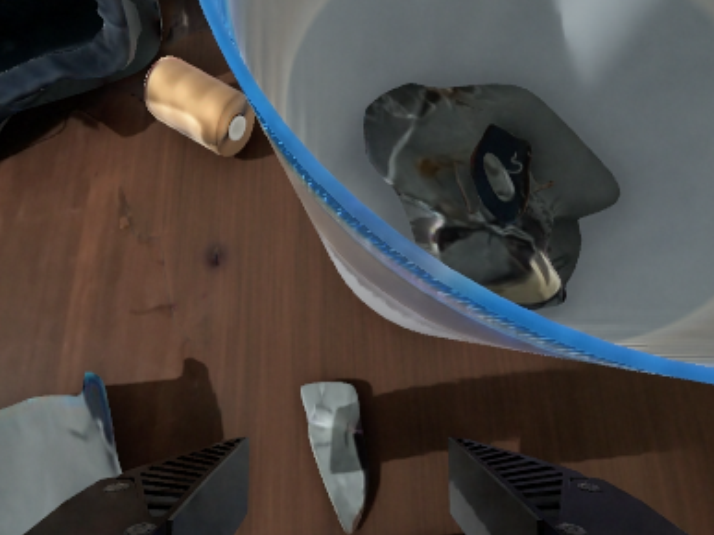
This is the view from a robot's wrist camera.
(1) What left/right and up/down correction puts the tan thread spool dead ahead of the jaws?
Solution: 0.075 m to the left and 0.163 m up
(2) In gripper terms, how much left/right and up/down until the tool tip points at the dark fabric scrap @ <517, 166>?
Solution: 0.076 m to the right and 0.127 m up
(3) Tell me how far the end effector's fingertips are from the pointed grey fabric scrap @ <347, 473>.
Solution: About 0.021 m
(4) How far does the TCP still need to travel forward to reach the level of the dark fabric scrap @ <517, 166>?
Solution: About 0.006 m
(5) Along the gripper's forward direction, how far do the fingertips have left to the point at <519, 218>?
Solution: About 0.006 m
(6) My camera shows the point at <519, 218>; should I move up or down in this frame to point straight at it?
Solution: Up
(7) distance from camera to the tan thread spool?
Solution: About 0.186 m
